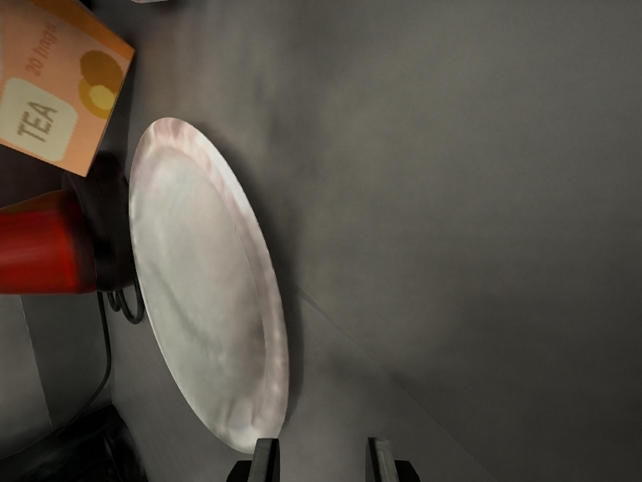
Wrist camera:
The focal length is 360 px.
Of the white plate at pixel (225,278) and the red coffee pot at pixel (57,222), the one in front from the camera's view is the white plate.
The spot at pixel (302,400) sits 21 cm from the camera.
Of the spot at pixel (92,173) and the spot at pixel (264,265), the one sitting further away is the spot at pixel (92,173).
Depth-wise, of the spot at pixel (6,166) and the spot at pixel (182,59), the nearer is the spot at pixel (182,59).
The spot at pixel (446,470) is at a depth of 14 cm.
